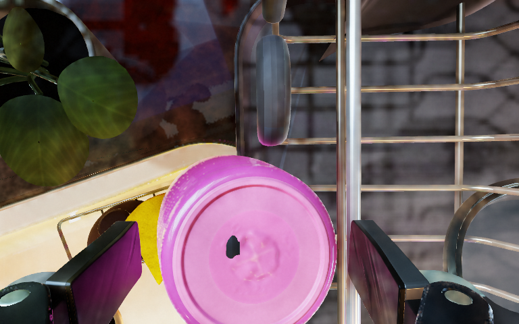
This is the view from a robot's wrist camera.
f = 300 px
1. Exercise: find the lateral displacement from the fingertips to the wire sink caddy. [meters] Use a full sentence.
The arm's lateral step to align the jaws with the wire sink caddy is 0.202 meters to the left.
2. Exercise: find the lateral displacement from the fingertips to the surface at (x=472, y=110). [meters] Use a full sentence.
The arm's lateral step to align the jaws with the surface at (x=472, y=110) is 0.160 meters to the right.
3. Exercise: find the lateral displacement from the fingertips to the surface at (x=393, y=24). [meters] Use a full sentence.
The arm's lateral step to align the jaws with the surface at (x=393, y=24) is 0.093 meters to the right.
4. Exercise: find the lateral displacement from the fingertips to the surface at (x=130, y=38). [meters] Use a full sentence.
The arm's lateral step to align the jaws with the surface at (x=130, y=38) is 0.093 meters to the left.
5. Distance from the jaw tips to the wire sink caddy along the approach axis? [meters] Use a full sentence.
Measured along the approach axis, the fingertips are short of the wire sink caddy by 0.181 meters.
6. Along the gripper's forward direction, how far do the fingertips have left to the surface at (x=393, y=24)? [meters] Use a full sentence.
To be level with the surface at (x=393, y=24), the gripper must still advance 0.108 meters.
7. How far must the jaws travel forward to reach the level of the surface at (x=130, y=38)? [meters] Use a full sentence.
The approach-axis offset between the TCP and the surface at (x=130, y=38) is 0.138 meters.
